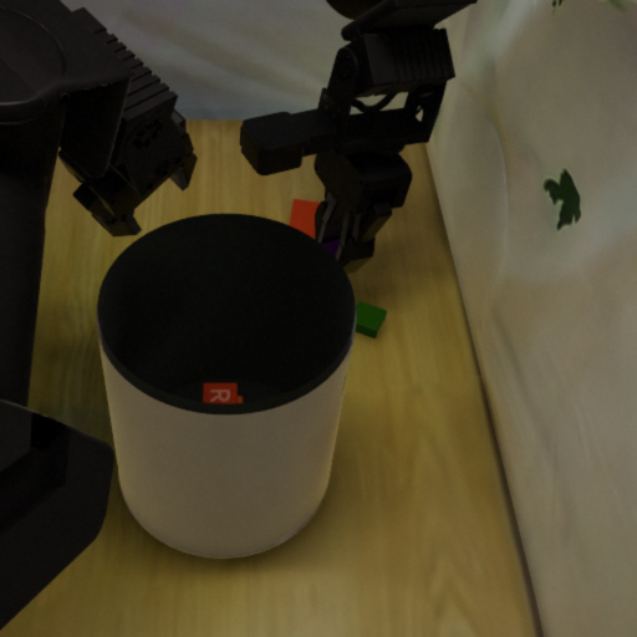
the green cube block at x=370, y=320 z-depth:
93.1 cm
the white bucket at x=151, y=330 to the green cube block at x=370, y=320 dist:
24.3 cm
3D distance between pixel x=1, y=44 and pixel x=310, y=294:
34.9 cm
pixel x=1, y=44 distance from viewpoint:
46.4 cm
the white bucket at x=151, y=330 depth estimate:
78.4 cm
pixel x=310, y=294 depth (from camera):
75.6 cm
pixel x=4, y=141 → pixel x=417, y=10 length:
39.2 cm
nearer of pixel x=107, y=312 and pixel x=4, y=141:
Pixel x=4, y=141
